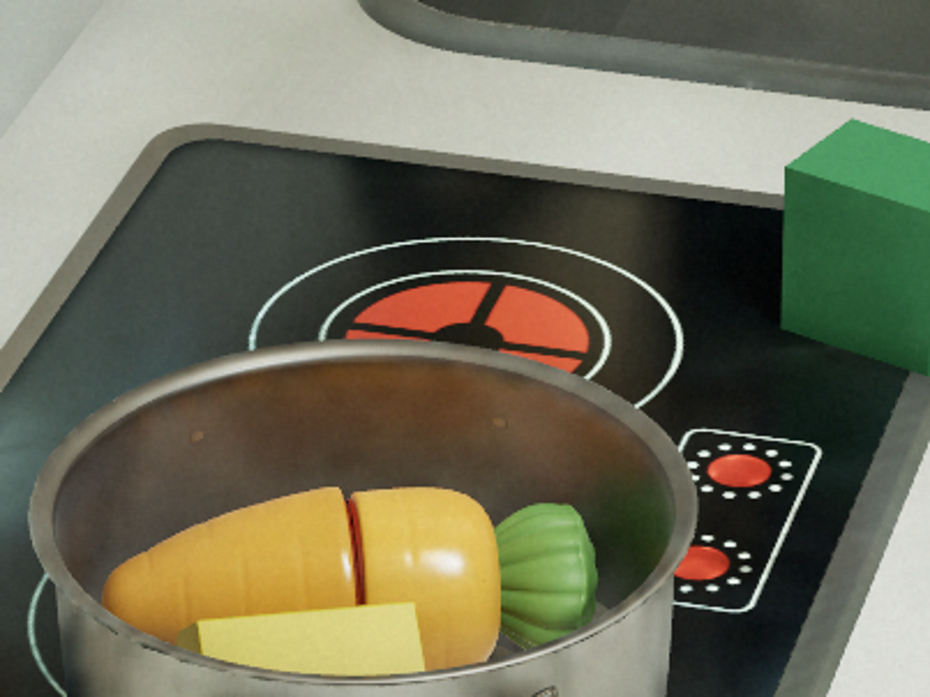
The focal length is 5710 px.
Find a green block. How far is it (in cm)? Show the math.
Position in the image: (917, 225)
Opposite edges: (884, 362), (894, 131)
Size in pixels = √((894 − 884)² + (362 − 131)²) = 231 px
Real size ≈ 4.9 cm
Distance = focal length × real size / size in pixels = 5710 × 4.9 / 231 = 121.1 cm
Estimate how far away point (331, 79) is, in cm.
131.5
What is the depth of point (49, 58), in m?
1.31
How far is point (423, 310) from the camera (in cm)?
121.6
